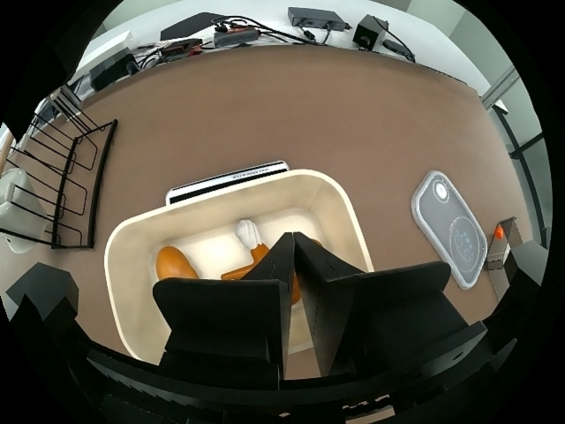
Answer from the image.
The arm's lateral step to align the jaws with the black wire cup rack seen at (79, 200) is 34.0 cm to the left.
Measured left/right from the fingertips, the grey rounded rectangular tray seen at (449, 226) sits 25.5 cm to the right.
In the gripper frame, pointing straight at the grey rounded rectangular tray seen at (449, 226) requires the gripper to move down.
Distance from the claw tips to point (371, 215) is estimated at 16.4 cm.
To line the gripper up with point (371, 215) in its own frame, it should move 10.9 cm to the right and 3.5 cm down.
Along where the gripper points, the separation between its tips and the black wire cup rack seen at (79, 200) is 12.1 cm.
